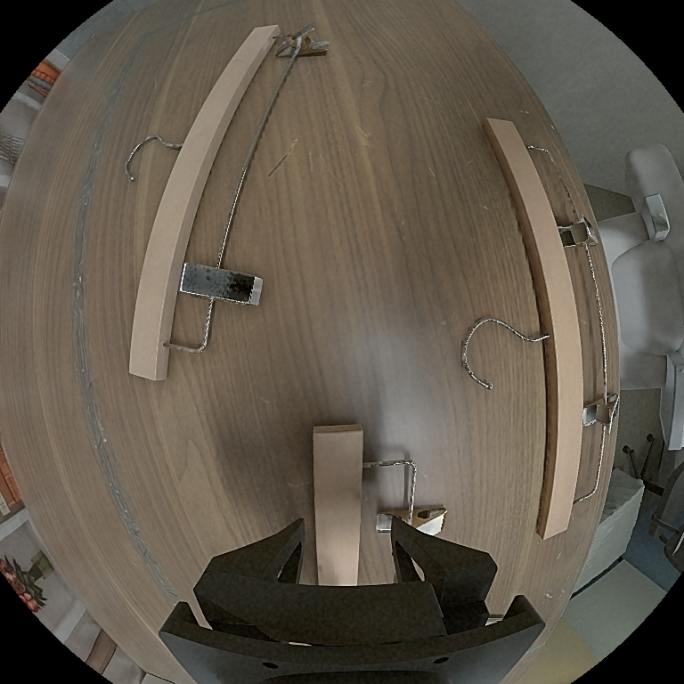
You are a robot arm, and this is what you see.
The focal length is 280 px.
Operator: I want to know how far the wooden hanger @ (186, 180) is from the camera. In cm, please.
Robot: 15.4 cm from the camera.
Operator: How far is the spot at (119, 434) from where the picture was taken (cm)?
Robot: The camera is 16.8 cm from the spot at (119, 434).
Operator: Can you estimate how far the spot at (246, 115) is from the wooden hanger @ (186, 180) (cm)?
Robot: I'd say 7.8 cm.
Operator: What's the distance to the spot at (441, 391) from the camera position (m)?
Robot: Approximately 0.170 m.
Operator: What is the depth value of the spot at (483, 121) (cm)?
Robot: I'd say 17.0 cm.
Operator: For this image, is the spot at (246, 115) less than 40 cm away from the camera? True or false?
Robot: True
